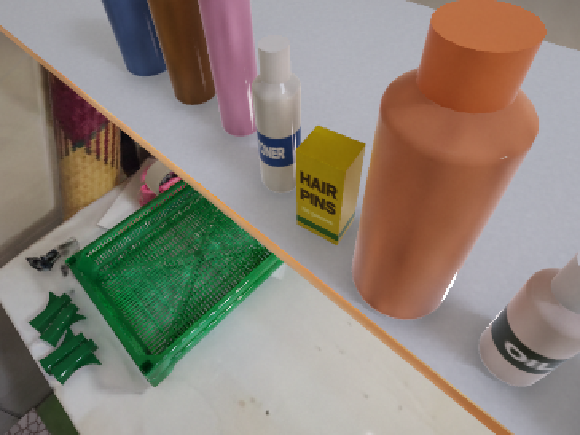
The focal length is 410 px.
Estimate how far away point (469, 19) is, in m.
0.12
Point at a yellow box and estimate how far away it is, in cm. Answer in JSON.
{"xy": [329, 164], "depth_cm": 19.6}
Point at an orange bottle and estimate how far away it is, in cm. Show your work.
Location: (418, 174)
Endpoints: (377, 117), (505, 191)
Apparent size = sqrt((505 - 377)^2 + (191 - 117)^2) = 148 px
Actual size: about 4.7 cm
Depth = focal length * actual size / apparent size = 410 * 4.7 / 148 = 13.0 cm
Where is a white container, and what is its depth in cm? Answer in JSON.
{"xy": [278, 176], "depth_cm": 25.5}
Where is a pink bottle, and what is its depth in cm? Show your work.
Location: (235, 91)
Endpoints: (205, 40), (252, 34)
Apparent size = sqrt((252 - 205)^2 + (40 - 34)^2) = 47 px
Actual size: about 3.0 cm
Depth = focal length * actual size / apparent size = 410 * 3.0 / 47 = 26.2 cm
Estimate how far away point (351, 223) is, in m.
0.25
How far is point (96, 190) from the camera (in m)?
0.97
